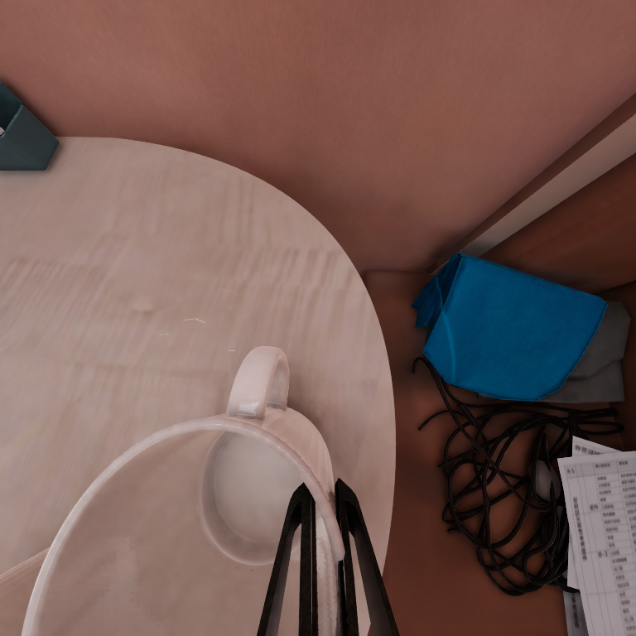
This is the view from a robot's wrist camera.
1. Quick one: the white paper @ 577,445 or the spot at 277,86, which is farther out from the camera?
The farther one is the white paper @ 577,445.
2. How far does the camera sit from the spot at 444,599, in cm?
That's 35.1 cm.
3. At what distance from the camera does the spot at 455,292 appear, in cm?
Close to 37.8 cm.
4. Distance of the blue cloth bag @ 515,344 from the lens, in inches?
15.5 in, roughly.
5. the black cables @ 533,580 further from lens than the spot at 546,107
Yes.
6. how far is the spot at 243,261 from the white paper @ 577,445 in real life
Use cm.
My estimate is 61.1 cm.
